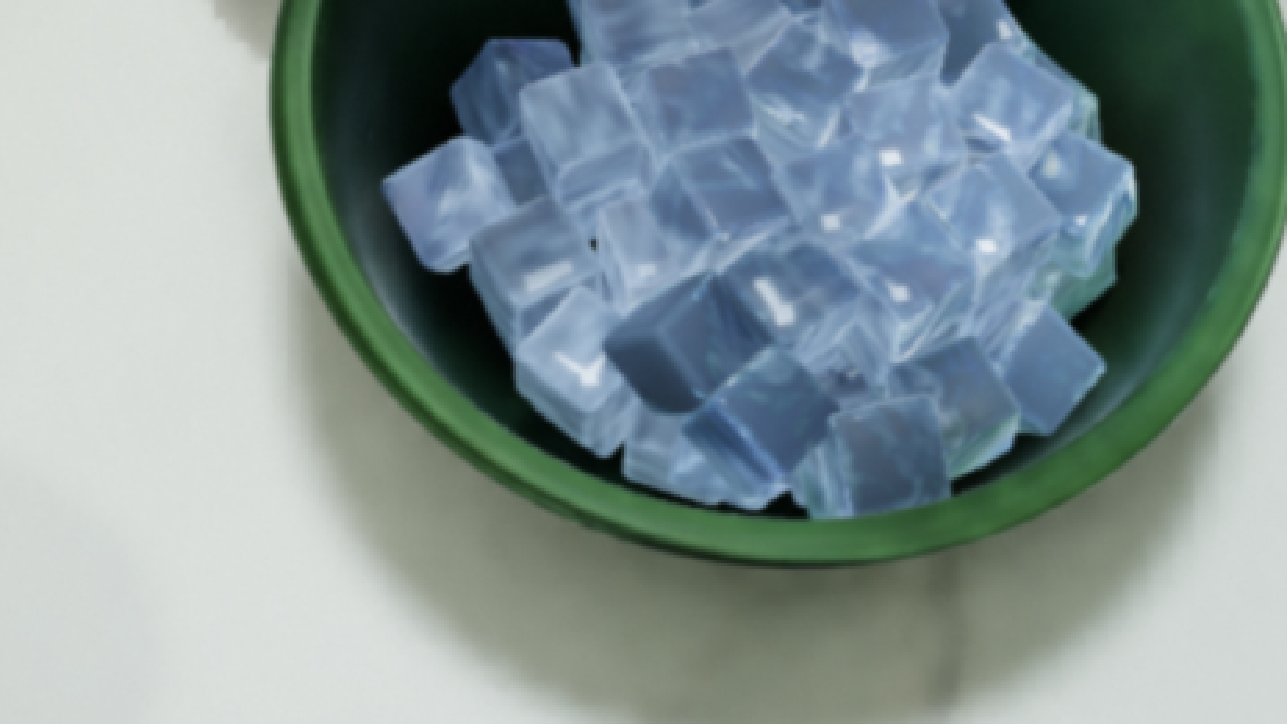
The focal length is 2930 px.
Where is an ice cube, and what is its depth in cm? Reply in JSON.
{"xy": [783, 287], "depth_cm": 49.5}
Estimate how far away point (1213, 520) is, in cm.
53.5
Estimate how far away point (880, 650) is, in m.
0.520
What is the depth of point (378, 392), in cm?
53.7
